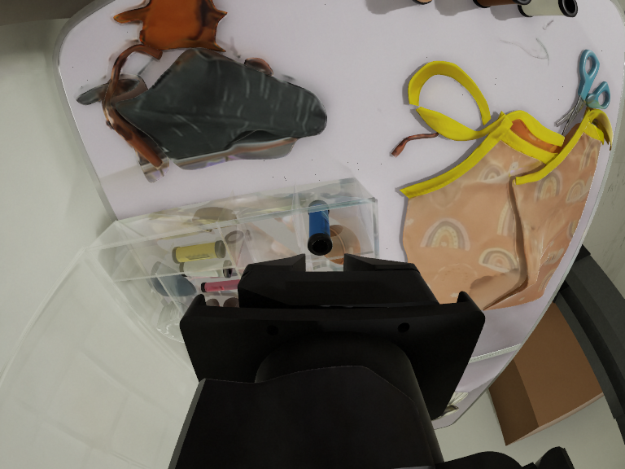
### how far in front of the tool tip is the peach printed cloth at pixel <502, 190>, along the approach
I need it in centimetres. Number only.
6.1

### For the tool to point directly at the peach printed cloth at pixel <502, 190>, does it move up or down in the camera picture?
up

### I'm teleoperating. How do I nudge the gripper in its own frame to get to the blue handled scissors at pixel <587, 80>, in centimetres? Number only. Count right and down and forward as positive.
(25.7, -16.9, 2.6)

